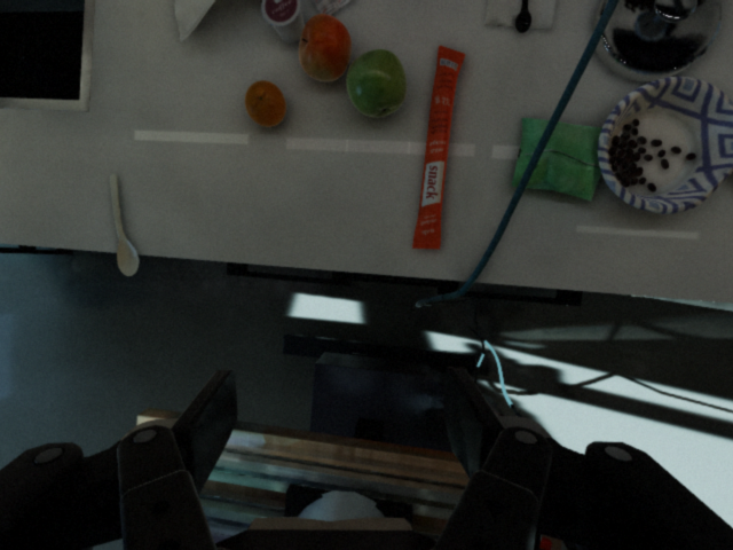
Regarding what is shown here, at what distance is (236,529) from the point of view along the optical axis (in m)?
0.501

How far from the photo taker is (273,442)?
534 millimetres

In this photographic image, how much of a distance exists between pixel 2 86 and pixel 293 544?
3.085 ft

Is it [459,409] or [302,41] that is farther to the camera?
[302,41]

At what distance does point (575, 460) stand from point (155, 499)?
3.60 inches

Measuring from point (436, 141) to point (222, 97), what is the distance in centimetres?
30.1

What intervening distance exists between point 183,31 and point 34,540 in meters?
0.568

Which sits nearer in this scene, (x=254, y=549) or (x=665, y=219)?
(x=254, y=549)

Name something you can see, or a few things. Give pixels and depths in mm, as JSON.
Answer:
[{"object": "red-orange fruit", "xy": [332, 53], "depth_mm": 420}, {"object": "blue patterned paper bowl", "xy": [707, 114], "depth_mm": 417}, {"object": "blue cable", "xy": [607, 9], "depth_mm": 323}, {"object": "green fruit", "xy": [379, 99], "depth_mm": 410}, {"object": "orange", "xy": [266, 114], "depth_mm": 444}, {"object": "red long packet", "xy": [439, 133], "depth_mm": 450}]

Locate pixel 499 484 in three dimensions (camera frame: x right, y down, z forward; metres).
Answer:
(0.025, 0.039, 0.067)

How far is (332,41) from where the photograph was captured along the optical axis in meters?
0.413

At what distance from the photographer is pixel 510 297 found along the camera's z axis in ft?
1.885

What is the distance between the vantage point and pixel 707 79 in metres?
0.436

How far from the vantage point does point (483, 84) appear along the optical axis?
1.501 ft

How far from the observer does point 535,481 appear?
0.241ft

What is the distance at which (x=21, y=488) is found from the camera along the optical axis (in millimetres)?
68

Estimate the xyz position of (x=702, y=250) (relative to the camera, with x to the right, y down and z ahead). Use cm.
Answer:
(40.3, -3.0, 44.2)
